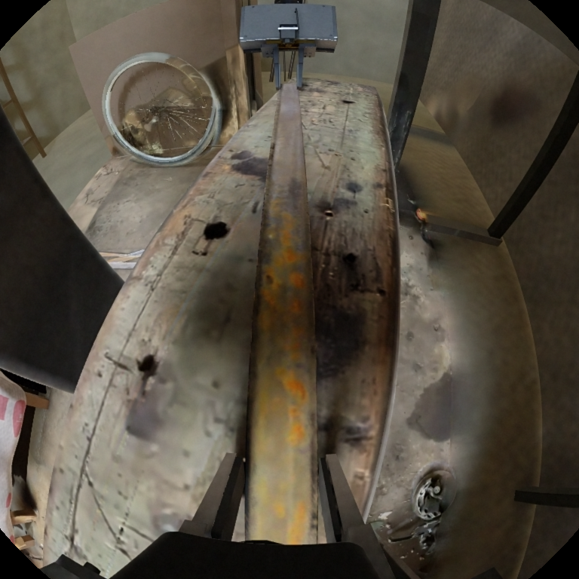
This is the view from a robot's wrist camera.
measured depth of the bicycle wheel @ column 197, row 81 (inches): 29
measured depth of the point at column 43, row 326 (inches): 6
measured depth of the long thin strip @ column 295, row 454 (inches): 4
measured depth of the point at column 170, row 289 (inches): 5
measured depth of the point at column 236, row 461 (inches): 3
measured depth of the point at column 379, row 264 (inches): 6
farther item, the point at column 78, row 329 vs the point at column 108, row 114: point at column 108, row 114
